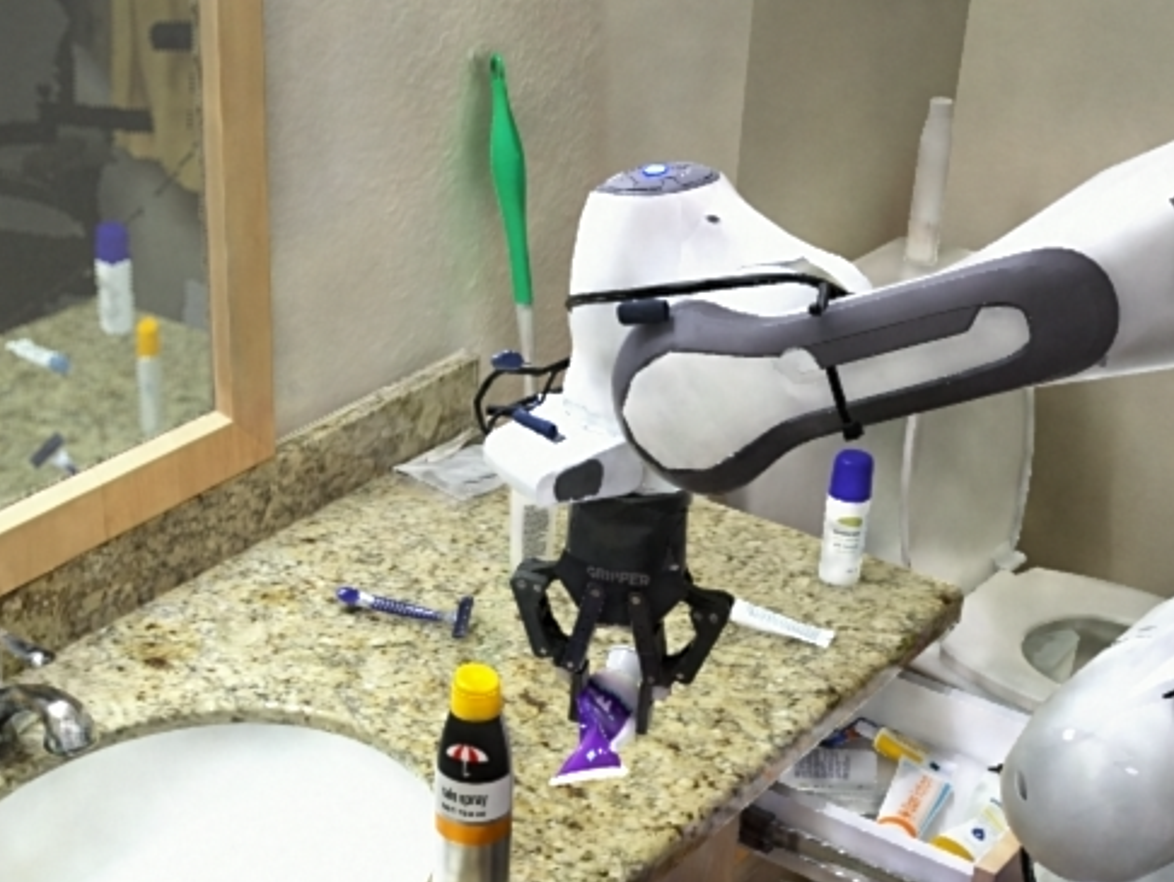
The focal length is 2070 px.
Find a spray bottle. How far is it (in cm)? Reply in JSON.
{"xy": [477, 873], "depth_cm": 141.6}
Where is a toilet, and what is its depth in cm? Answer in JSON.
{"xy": [984, 639], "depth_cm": 258.0}
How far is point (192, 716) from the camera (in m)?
1.690
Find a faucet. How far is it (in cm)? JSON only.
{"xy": [68, 723], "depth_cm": 153.8}
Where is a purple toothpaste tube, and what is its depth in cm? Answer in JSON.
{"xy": [590, 757], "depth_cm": 124.7}
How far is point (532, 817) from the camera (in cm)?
155.9
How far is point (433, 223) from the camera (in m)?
2.014
